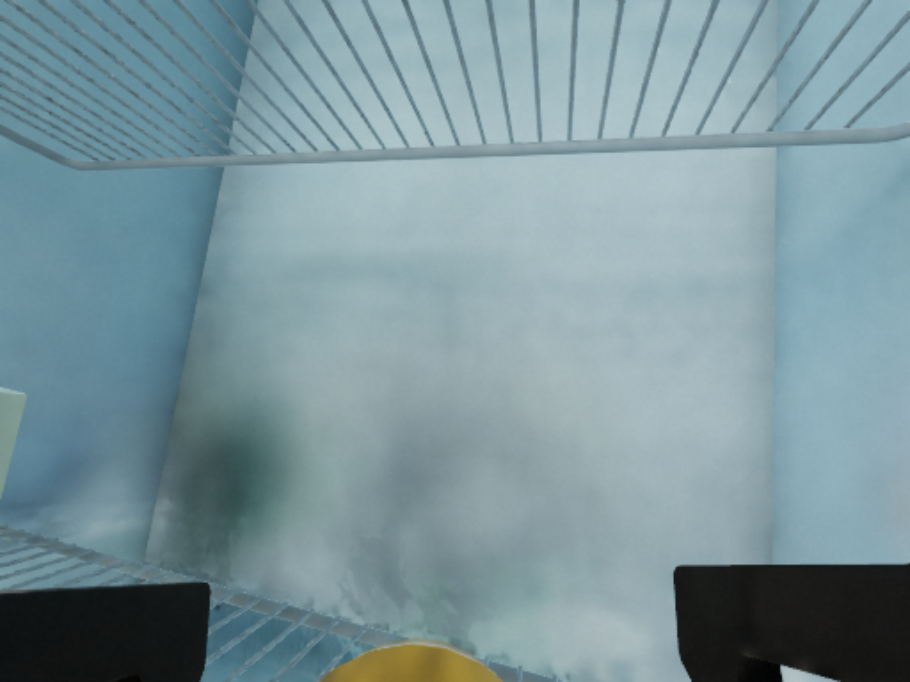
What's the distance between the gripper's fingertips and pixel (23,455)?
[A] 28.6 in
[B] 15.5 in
B
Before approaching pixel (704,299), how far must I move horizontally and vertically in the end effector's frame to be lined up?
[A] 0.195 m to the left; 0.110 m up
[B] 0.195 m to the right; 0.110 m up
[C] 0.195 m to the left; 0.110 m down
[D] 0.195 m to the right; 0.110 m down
B
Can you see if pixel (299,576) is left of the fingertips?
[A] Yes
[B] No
A
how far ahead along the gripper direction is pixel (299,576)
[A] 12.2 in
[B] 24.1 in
A
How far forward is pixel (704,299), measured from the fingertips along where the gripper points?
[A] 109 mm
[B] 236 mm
B
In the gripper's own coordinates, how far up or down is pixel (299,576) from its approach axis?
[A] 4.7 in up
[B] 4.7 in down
B
